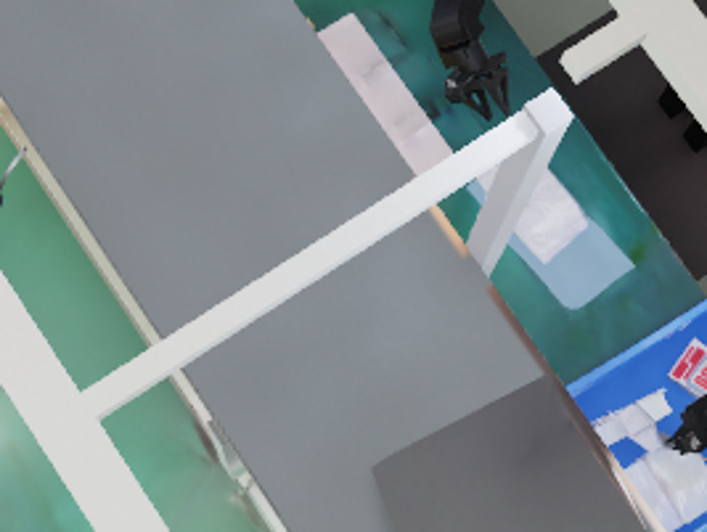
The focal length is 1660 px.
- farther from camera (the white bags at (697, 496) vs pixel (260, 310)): The white bags at (697, 496).
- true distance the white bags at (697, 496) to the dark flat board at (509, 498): 0.62 m.
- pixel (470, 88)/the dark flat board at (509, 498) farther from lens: Pixel (470, 88).
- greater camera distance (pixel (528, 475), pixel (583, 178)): Pixel (583, 178).
